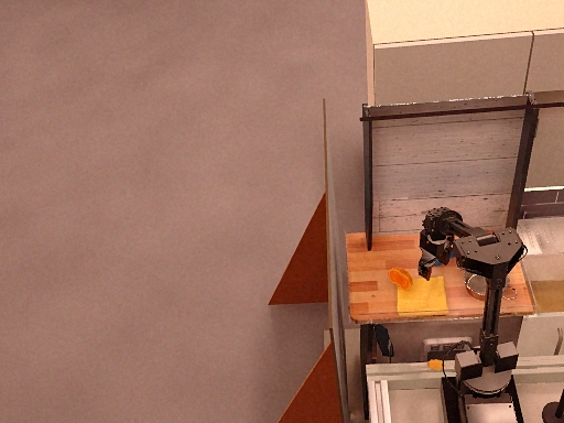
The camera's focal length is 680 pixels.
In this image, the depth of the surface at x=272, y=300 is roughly 2.18 m.
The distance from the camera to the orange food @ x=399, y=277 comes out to 1.52 m.
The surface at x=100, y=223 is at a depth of 2.56 m.
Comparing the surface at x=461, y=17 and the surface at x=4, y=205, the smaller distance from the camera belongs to the surface at x=461, y=17.
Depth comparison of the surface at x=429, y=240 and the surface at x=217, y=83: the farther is the surface at x=217, y=83.
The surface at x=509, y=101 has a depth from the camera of 1.37 m.
